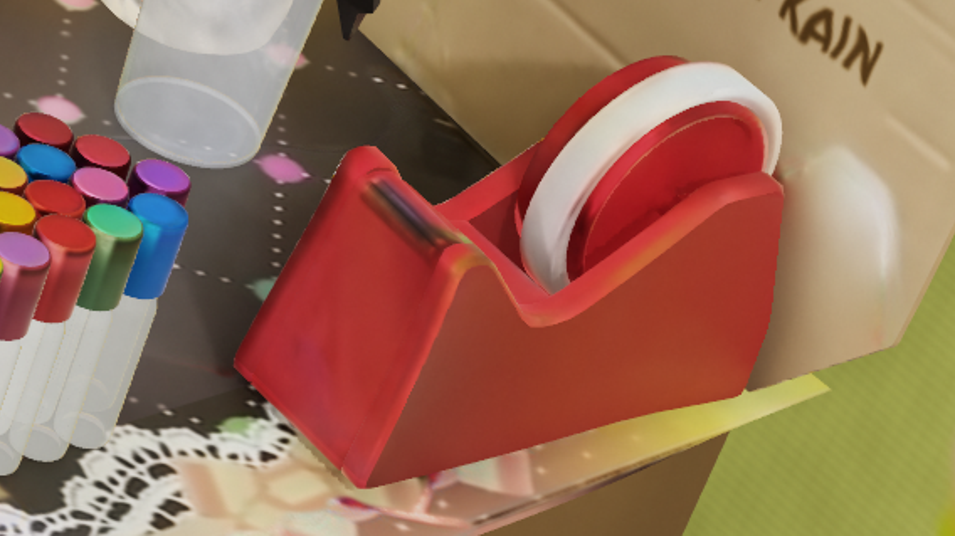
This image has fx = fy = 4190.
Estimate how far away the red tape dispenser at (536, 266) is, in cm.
124.6
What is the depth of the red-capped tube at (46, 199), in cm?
117.6
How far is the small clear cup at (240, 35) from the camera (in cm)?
128.7
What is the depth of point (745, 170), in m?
1.246
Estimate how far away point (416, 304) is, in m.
1.148
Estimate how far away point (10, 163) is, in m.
1.109
